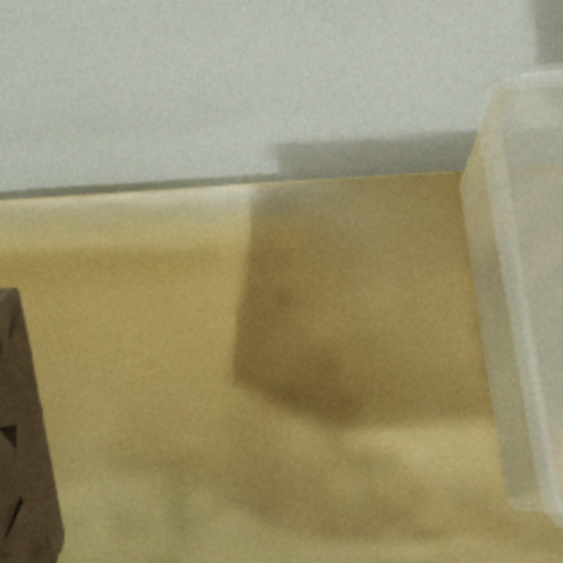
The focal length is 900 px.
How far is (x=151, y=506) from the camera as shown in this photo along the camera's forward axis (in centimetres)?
17.6

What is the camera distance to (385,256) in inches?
7.53

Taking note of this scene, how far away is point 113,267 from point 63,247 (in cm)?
1.1

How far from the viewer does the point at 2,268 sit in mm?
189

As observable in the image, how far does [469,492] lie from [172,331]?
2.71 inches

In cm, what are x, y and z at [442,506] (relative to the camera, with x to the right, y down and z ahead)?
(3.2, 4.5, 17.7)

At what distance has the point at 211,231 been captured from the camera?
19.2 centimetres

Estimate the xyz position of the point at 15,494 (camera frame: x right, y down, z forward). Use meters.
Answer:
(-0.018, 0.015, 0.062)

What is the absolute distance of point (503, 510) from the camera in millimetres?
177

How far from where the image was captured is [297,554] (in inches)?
6.83

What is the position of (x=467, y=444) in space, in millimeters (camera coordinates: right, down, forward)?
(38, 33, 180)

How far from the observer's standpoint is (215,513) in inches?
6.91

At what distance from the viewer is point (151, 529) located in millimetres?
175

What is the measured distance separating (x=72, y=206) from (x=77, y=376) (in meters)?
0.037

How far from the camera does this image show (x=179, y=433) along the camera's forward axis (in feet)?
0.590
